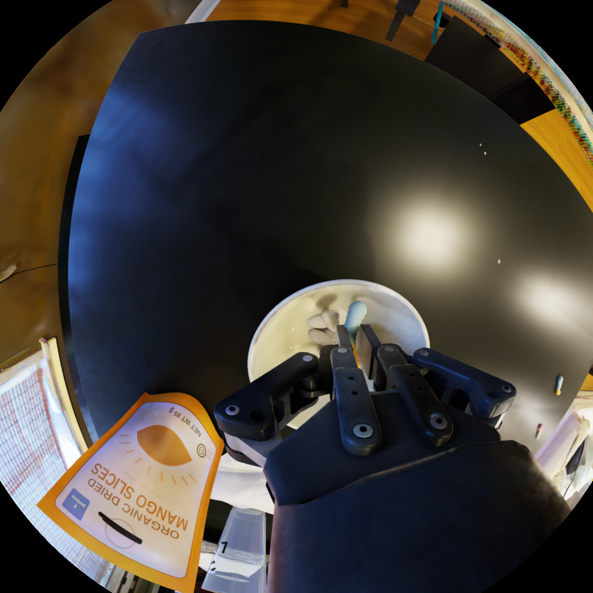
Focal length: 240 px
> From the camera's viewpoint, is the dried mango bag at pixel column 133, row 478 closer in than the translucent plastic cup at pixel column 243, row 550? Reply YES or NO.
YES
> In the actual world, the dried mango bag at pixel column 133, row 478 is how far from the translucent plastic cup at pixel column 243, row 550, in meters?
about 0.225 m
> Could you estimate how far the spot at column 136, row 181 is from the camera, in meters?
about 0.172 m
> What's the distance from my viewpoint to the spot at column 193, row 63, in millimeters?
about 138 mm
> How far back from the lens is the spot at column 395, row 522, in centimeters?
about 2.2 cm
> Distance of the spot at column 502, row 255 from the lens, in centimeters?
about 17.9 cm
